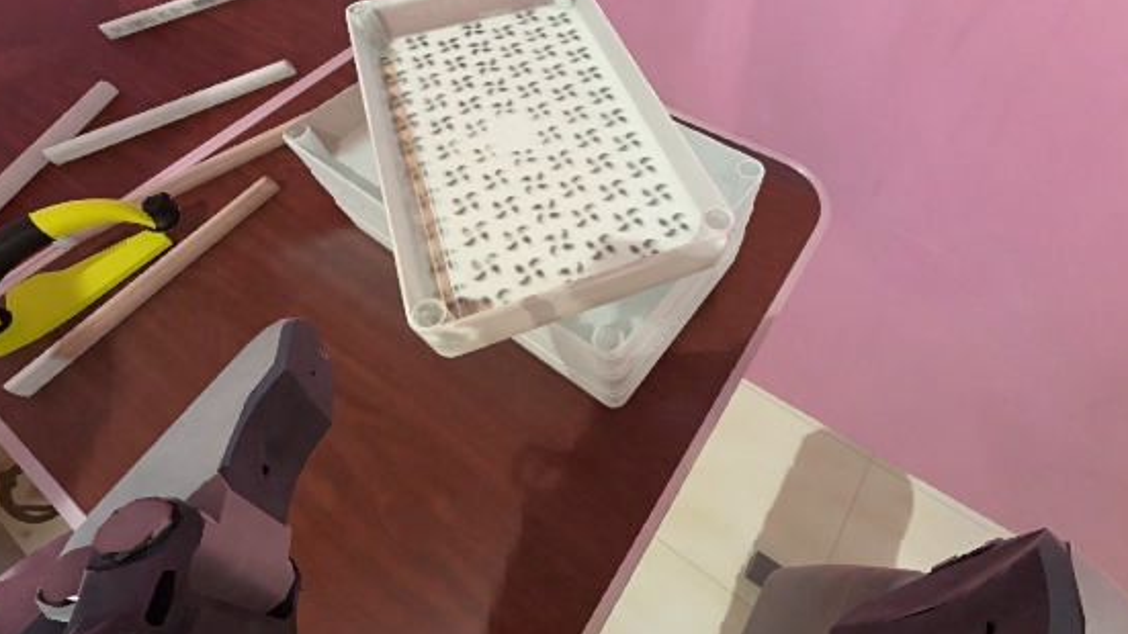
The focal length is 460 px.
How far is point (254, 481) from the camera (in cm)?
8.0
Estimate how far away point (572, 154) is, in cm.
32.0
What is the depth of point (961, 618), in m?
0.063
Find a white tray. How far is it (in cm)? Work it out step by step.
Pixel: (541, 195)
Opposite edges: (381, 184), (675, 123)
Apparent span = √((675 − 381)² + (184 − 123)²) = 300 px
True span ≈ 19.1 cm
Distance from the camera = focal length × true span ÷ apparent span = 460 × 19.1 ÷ 300 = 29.3 cm
